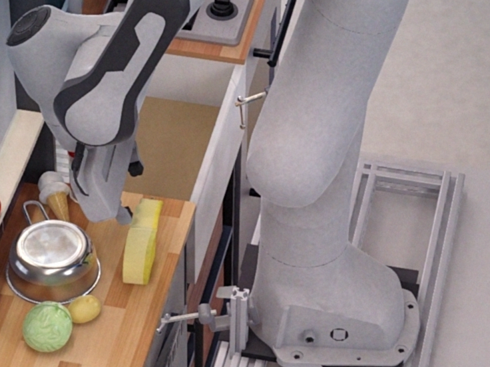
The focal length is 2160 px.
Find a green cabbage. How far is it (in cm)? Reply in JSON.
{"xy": [52, 329], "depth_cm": 272.5}
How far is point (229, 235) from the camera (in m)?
3.43
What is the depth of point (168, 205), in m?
2.97
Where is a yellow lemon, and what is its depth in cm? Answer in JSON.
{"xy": [80, 311], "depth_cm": 278.0}
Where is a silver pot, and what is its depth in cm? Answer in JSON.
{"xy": [34, 262], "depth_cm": 281.2}
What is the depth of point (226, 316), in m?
2.72
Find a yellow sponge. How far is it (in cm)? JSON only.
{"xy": [146, 236], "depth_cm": 279.5}
